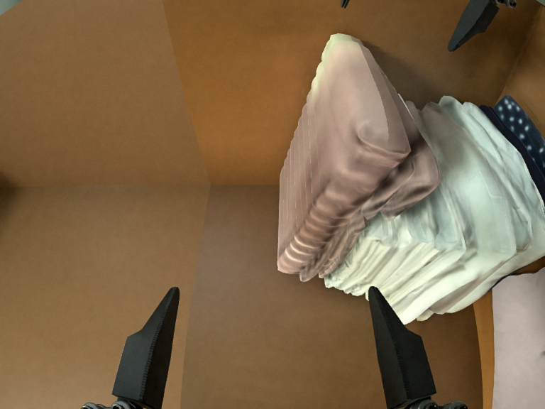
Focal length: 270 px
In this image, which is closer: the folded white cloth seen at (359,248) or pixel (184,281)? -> The folded white cloth seen at (359,248)
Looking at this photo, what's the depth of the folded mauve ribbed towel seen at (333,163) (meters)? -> Approx. 0.259 m
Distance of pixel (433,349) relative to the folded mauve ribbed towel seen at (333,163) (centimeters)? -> Approx. 45.7 cm
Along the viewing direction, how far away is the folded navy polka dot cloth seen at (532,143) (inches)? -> Approx. 11.0 in
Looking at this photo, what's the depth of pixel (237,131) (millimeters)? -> Approx. 517 mm
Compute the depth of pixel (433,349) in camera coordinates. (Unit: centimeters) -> Approx. 42.0 cm
